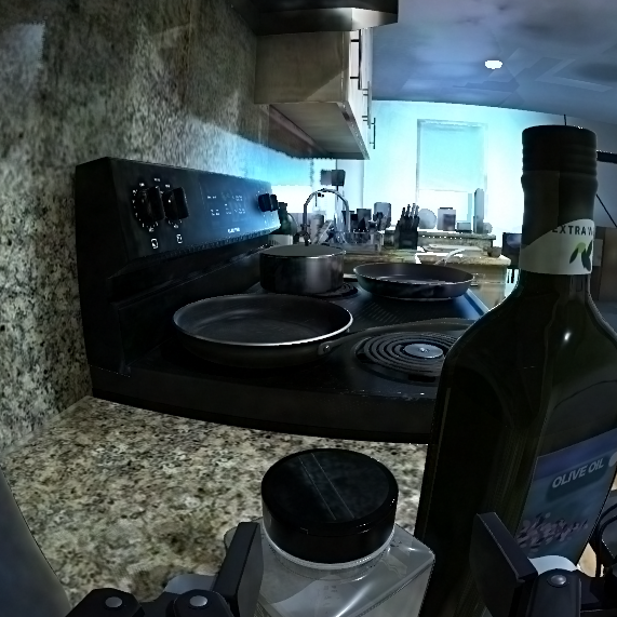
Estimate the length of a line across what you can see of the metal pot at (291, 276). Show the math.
Physical size ≈ 20.1 cm
Edge pixels: (260, 274), (343, 273)
Size in pixels = √((343 - 260)² + (274 - 273)²) = 83 px
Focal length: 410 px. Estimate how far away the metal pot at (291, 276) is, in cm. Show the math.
Distance from the camera = focal length · physical size / size in pixels = 410 · 20.1 / 83 = 99.3 cm
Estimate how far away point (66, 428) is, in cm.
41.6
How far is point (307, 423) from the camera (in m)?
0.470
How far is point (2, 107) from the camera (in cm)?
32.9
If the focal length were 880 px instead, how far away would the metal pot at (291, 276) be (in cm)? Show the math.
Distance from the camera = focal length · physical size / size in pixels = 880 · 20.1 / 83 = 213.1 cm
